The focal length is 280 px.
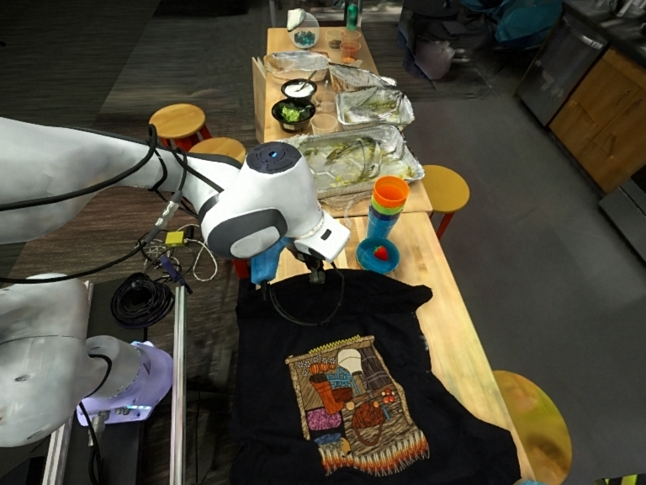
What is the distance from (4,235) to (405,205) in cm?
93.9

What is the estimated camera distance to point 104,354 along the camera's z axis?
0.519 m

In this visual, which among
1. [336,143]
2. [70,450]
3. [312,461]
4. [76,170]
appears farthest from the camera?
[336,143]

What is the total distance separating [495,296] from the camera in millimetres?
1876

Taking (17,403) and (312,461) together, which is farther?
(312,461)

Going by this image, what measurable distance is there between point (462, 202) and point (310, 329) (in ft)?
3.579

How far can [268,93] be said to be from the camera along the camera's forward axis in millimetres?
1365

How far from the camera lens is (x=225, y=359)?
162.6 centimetres

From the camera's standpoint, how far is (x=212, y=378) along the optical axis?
157.3 cm

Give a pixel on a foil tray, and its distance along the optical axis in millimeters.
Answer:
[347, 74], 1287 millimeters

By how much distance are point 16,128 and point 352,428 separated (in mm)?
706

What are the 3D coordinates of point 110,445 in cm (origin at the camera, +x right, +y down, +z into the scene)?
(-49.4, 47.3, 65.2)

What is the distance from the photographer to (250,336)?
708 millimetres

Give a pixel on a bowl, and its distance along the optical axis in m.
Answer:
(370, 263), 0.830 m

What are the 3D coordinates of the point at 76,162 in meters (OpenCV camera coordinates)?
(-0.233, -0.075, 0.264)

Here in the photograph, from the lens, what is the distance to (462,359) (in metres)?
0.703

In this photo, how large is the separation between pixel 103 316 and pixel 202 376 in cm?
93.7

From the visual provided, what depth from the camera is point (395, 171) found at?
107.5 centimetres

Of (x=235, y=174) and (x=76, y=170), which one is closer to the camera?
(x=76, y=170)
